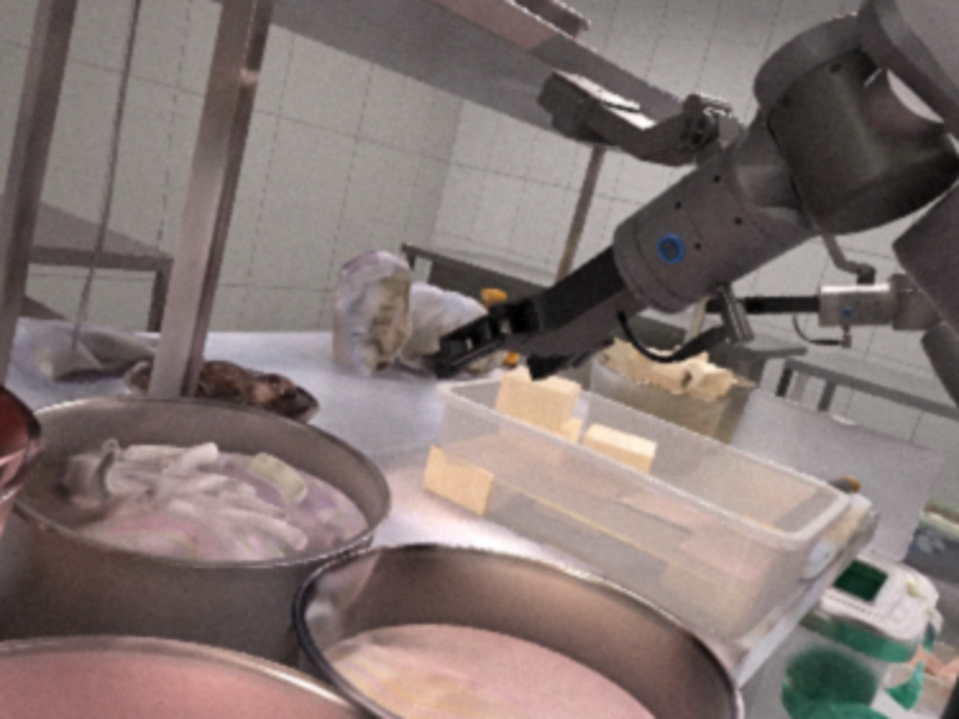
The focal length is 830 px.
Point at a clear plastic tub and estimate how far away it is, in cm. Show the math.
Pixel: (678, 533)
Edges: (442, 428), (802, 572)
Size in pixels = sqrt((802 - 442)**2 + (572 - 428)**2) = 388 px
Physical size ~ 35.1 cm
Distance = focal length * physical size / size in pixels = 830 * 35.1 / 388 = 75.1 cm
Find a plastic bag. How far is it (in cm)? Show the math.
Pixel: (372, 341)
Edges: (332, 314), (408, 314)
Size in pixels = 408 - 332 = 76 px
Physical size ~ 12.2 cm
Distance = focal length * physical size / size in pixels = 830 * 12.2 / 76 = 133.2 cm
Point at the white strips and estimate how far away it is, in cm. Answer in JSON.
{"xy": [228, 495], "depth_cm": 45.0}
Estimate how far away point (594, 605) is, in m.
0.41
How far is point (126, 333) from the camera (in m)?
0.99
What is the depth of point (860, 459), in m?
1.59
